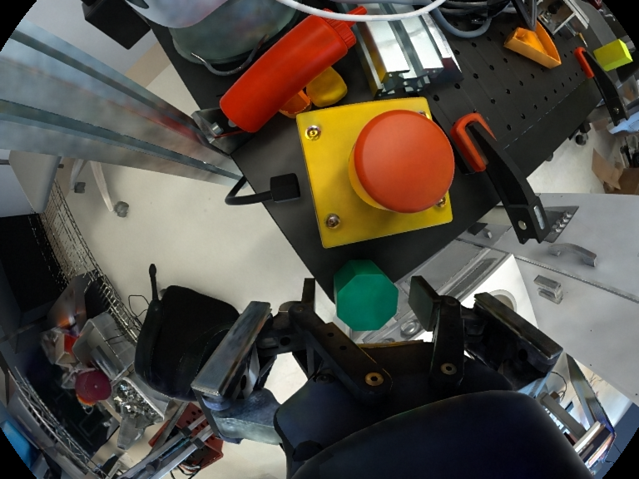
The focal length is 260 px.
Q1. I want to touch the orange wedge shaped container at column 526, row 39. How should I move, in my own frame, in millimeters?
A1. right 177; up 233; forward 31

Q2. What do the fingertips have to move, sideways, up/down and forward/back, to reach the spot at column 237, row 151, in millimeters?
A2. left 91; up 93; forward 32

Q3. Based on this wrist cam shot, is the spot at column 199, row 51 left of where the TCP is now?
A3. yes

